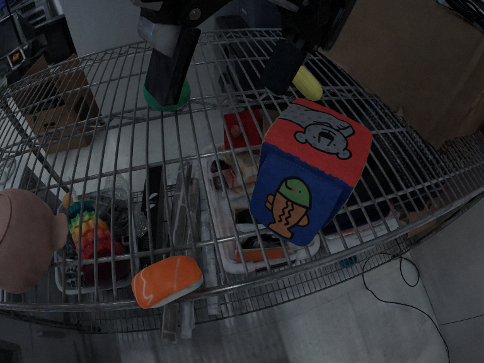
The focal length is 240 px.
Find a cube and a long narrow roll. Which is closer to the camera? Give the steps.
Cube: pixel (302, 166), depth ~ 17.1 cm
Long narrow roll: pixel (189, 322), depth ~ 62.2 cm
Comparison: 17.1 < 62.2
Answer: cube
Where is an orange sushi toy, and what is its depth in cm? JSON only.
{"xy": [150, 290], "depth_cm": 15.8}
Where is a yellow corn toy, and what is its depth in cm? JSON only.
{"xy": [307, 87], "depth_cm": 32.5}
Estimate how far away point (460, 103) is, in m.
0.233
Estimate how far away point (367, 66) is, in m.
0.355
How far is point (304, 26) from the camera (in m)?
0.124
